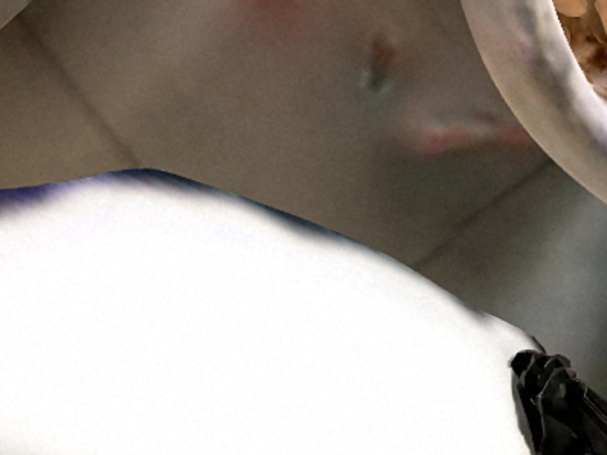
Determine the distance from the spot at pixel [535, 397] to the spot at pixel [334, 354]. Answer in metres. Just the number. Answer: 0.015
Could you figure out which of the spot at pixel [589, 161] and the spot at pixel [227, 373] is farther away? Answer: spot at pixel [589, 161]
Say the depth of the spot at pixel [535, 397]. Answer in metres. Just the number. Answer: 0.092
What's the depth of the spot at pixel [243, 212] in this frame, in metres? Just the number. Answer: 0.097
